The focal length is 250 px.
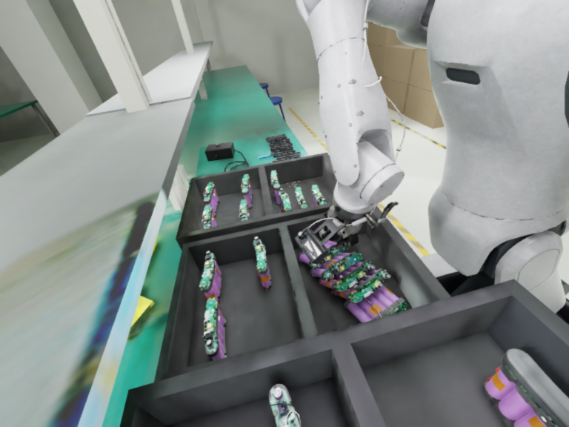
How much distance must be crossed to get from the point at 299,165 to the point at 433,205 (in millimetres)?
544

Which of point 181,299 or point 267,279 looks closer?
point 181,299

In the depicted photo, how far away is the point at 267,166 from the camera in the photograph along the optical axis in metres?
1.015

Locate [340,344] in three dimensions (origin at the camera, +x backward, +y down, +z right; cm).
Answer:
(-33.3, 17.2, 7.3)

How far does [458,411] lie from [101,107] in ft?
3.986

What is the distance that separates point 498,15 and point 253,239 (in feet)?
2.051

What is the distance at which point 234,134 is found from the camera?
167.6 cm

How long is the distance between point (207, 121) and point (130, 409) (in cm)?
198.4

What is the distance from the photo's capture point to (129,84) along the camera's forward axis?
30.05 inches

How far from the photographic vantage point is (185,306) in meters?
0.594

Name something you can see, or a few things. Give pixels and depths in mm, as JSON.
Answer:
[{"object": "grey plastic cover", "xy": [555, 410], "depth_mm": 257}, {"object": "purple battery pack", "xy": [504, 392], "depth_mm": 323}]

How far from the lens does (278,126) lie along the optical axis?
1.699 m

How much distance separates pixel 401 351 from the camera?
15.17 inches

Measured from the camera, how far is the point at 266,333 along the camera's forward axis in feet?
1.887

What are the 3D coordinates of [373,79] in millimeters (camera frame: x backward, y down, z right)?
(-396, -209, 139)

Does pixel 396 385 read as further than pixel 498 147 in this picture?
No

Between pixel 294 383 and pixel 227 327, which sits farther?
pixel 227 327

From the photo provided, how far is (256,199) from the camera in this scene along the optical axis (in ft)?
3.301
